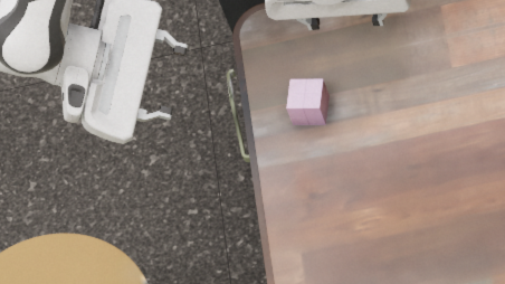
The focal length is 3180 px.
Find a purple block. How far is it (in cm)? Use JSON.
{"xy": [301, 103], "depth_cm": 461.4}
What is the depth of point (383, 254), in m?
4.514
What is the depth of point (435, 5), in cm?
469.6
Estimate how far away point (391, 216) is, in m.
4.541
